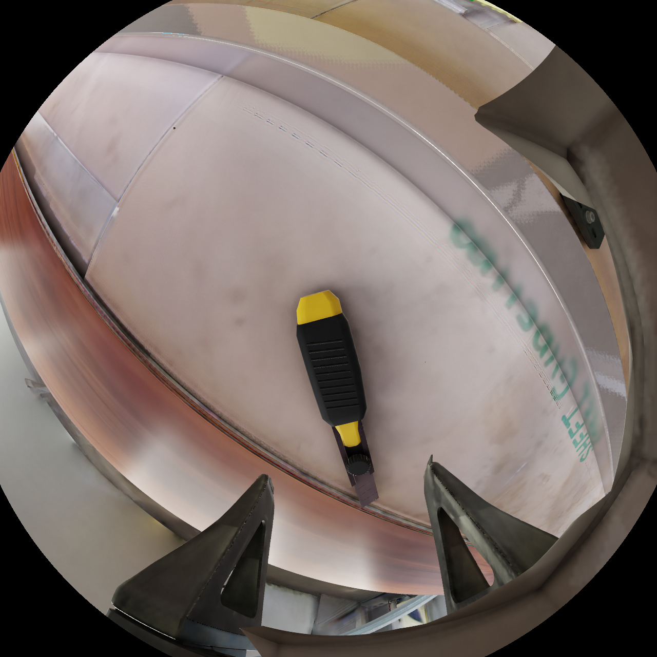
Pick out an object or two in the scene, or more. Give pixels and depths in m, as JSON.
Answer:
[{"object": "long rail", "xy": [542, 251], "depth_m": 0.107}]

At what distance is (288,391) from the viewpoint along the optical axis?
0.580 feet

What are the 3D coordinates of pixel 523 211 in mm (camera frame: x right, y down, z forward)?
(112, -67, 102)

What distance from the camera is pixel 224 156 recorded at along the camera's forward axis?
141 mm

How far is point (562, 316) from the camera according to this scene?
0.122m

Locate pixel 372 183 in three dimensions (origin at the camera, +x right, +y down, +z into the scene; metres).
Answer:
(0.030, -0.098, 0.148)

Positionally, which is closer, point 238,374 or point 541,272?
point 541,272

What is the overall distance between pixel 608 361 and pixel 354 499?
0.904 ft

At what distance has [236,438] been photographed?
17.9 cm

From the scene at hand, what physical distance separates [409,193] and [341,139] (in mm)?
61

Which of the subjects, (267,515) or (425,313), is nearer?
(267,515)

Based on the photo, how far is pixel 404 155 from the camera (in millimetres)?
122

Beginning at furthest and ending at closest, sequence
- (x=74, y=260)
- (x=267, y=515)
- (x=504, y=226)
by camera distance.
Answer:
(x=74, y=260) → (x=504, y=226) → (x=267, y=515)

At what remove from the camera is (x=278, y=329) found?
0.167 metres

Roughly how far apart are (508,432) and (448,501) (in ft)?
0.638

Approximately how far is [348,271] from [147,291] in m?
0.157

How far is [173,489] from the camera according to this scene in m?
0.191

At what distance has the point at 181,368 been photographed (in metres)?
0.174
